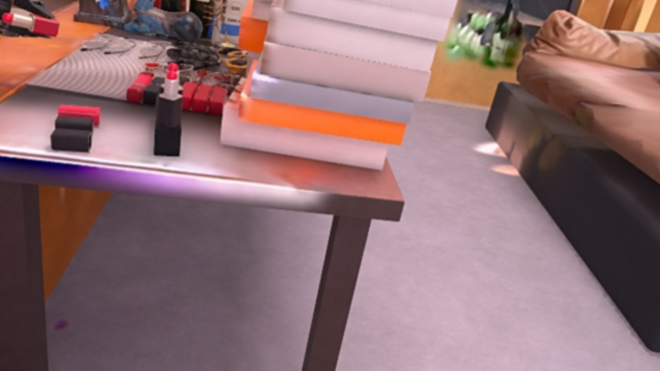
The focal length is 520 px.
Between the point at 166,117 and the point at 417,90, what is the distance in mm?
307

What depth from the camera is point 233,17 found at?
1.14 meters

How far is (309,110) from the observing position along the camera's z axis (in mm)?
648

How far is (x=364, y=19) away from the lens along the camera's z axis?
1.924 ft

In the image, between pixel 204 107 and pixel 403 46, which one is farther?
pixel 204 107

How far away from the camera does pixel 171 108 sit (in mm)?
628

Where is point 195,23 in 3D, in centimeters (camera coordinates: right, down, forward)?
(-29.2, -35.6, 114.9)

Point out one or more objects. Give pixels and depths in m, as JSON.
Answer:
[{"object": "black lipstick", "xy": [168, 110], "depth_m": 0.630}]

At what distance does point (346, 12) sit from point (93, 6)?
780mm

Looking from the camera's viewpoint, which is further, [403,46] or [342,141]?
[342,141]

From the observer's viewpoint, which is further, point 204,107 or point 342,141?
point 204,107

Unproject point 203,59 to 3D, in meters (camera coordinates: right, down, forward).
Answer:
(-0.237, -0.239, 0.996)

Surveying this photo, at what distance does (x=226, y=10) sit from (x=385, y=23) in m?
0.65

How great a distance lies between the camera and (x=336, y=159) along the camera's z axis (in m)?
0.72

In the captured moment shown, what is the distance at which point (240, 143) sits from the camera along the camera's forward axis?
0.71 m

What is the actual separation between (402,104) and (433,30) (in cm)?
9.8

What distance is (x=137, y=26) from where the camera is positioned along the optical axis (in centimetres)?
113.7

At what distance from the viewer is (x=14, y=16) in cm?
65.9
